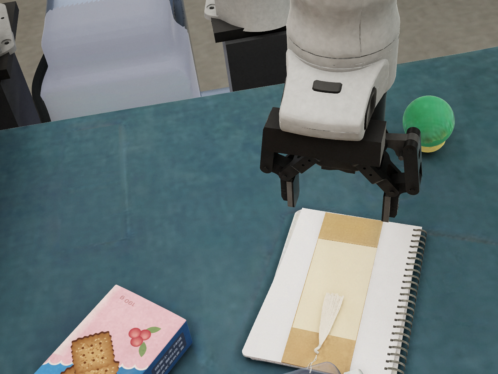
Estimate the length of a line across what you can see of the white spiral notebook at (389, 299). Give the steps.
True size ≈ 5.3 cm
Endpoints: (366, 295), (415, 304)
Size in pixels = sqrt((415 - 366)^2 + (304 - 295)^2) = 50 px
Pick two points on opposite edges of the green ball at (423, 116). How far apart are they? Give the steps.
True size ≈ 6.4 cm
Endpoints: (408, 104), (449, 136)
Size in pixels = sqrt((449 - 408)^2 + (136 - 104)^2) = 52 px
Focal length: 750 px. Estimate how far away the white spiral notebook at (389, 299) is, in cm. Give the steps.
Depth = focal length * true size / size in pixels = 750 * 5.3 / 50 = 79.5 cm
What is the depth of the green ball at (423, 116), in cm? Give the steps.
Depth = focal length * true size / size in pixels = 750 * 6.4 / 52 = 92.3 cm
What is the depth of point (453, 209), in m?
0.907
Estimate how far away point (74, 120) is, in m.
1.099
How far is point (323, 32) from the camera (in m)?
0.549
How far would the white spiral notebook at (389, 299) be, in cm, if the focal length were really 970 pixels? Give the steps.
Depth = focal length * true size / size in pixels = 970 * 5.3 / 50 = 102.8 cm
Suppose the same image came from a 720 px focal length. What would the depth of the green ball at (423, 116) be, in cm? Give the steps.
Depth = focal length * true size / size in pixels = 720 * 6.4 / 52 = 88.6 cm
